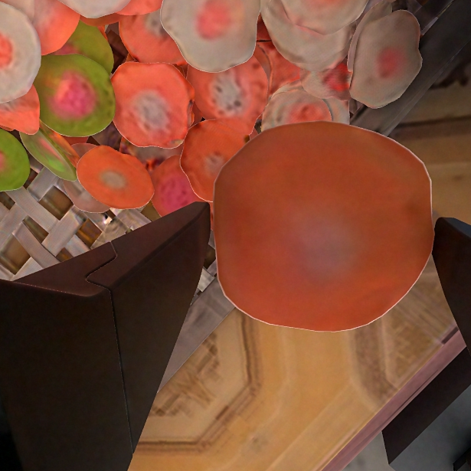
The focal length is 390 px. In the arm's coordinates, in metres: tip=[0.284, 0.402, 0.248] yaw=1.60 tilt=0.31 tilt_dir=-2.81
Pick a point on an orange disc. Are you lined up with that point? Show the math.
Orange disc: at (127, 178)
Where the gripper would land: (320, 173)
Error right in the picture: about -0.159 m
Error up in the picture: about -0.013 m
Picture right, in the arm's axes = (cos(yaw), sin(yaw)) = (cos(1.60), sin(1.60)) = (-0.029, 1.000)
Picture up, in the arm's axes = (-sin(yaw), cos(yaw)) = (-1.000, -0.029)
Move = error right * picture right + error up * picture up = -0.159 * (-0.029, 1.000) + (-0.013) * (-1.000, -0.029) = (0.018, -0.159) m
New position = tip + move = (0.284, 0.402) + (0.018, -0.159) = (0.302, 0.243) m
Distance to move = sqrt(0.018^2 + (-0.159)^2) = 0.160 m
Lined up (within 0.02 m)? 0.160 >= 0.02, so no
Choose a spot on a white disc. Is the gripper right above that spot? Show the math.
White disc: at (227, 31)
Where the gripper would land: (320, 173)
Error right in the picture: about -0.071 m
Error up in the picture: about 0.098 m
Picture right, in the arm's axes = (cos(yaw), sin(yaw)) = (cos(1.60), sin(1.60)) = (-0.029, 1.000)
Picture up, in the arm's axes = (-sin(yaw), cos(yaw)) = (-1.000, -0.029)
Move = error right * picture right + error up * picture up = -0.071 * (-0.029, 1.000) + 0.098 * (-1.000, -0.029) = (-0.096, -0.074) m
New position = tip + move = (0.284, 0.402) + (-0.096, -0.074) = (0.188, 0.328) m
Distance to move = sqrt((-0.096)^2 + (-0.074)^2) = 0.121 m
Lined up (within 0.02 m)? 0.121 >= 0.02, so no
